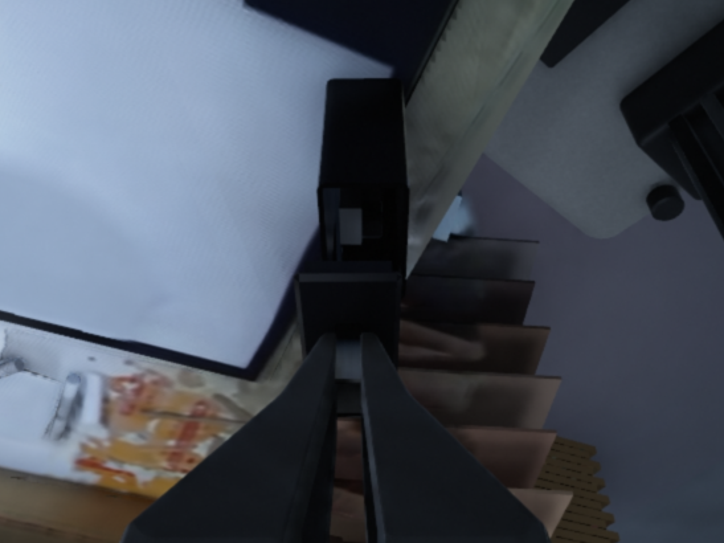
Say how much deeper point [191, 89] sits than point [331, 489].
a. 0.3 in b. 2.6 in c. 0.7 in d. 1.3 in
b
Give the depth of point [597, 205] relative to the camera.
a. 34.6 in b. 18.3 in
a
Tell me the distance from the viewpoint to point [696, 27].
a. 44.2 in b. 70.3 in c. 27.8 in d. 17.5 in
c
Depth estimate for point [403, 73], please.
a. 7.9 in b. 19.8 in c. 12.5 in d. 31.3 in
a
depth from camera for point [19, 282]
a. 15.8 in b. 23.7 in c. 35.7 in d. 10.5 in
d
